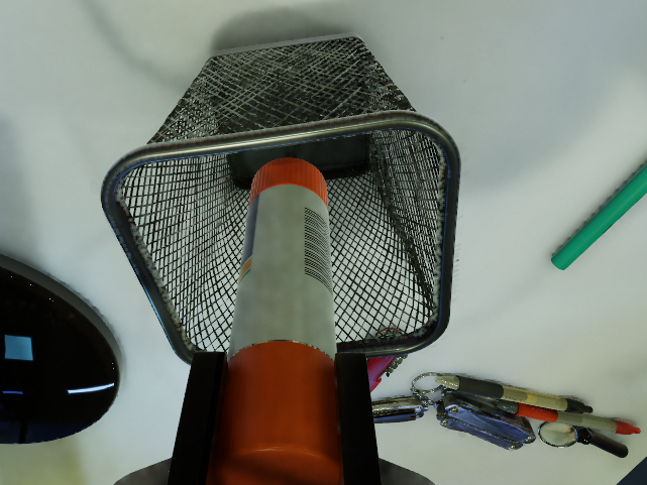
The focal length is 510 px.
Could you figure out which of the multitool at pixel (463, 419) and the point at (126, 318) is farther away?
the multitool at pixel (463, 419)
Which object lies further away from the lens, the point at (595, 312) or the point at (479, 480)?
the point at (479, 480)
What's the distance to the red-tipped pen at pixel (516, 408) from the camera position in millimeters?
414 mm
So how far is the multitool at pixel (463, 419) from the black mesh pen holder at pixel (335, 130) in millimeters?
339 mm
Distance of the point at (467, 420) relative to the red-tipped pen at pixel (516, 408) in millimeters?
42 mm
Pick the farther one: the black mesh pen holder at pixel (335, 130) or the point at (467, 420).
the point at (467, 420)
Do you think the point at (100, 38) or the point at (147, 411) is closer to the camera?
the point at (100, 38)
what is distance of the point at (463, 275) to the camera
Use millimeters.
325 mm
